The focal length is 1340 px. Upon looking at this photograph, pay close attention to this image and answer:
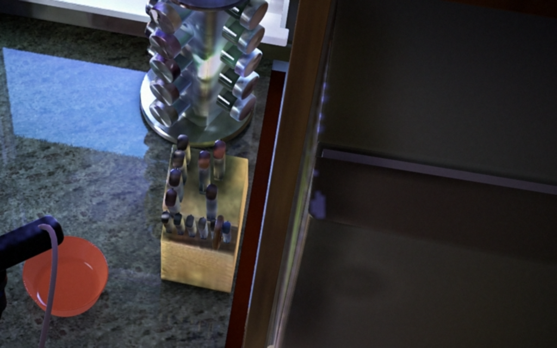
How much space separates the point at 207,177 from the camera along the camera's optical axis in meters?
1.748

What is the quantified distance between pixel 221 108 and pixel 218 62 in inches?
5.46

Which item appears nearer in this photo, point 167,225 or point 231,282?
point 167,225

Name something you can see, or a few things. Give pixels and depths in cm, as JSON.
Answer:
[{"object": "knife", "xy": [174, 199], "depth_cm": 169.4}]

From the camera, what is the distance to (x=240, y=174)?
1.822 m

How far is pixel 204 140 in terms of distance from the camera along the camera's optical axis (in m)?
2.076

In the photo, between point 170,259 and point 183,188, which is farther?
point 170,259

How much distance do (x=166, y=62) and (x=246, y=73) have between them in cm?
12.1

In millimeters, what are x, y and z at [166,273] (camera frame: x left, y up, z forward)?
(163, -144, 1944)

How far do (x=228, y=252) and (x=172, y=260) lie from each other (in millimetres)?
93

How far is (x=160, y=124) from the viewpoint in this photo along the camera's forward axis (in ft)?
6.838

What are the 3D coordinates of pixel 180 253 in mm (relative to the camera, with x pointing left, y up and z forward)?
(138, -112, 1888)

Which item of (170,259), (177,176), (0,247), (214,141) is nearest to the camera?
(0,247)

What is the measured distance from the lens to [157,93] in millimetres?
1995

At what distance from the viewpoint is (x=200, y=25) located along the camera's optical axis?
74.06 inches

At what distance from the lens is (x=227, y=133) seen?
2087 mm

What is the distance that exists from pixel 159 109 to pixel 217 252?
0.275m

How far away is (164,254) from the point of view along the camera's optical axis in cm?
189.7
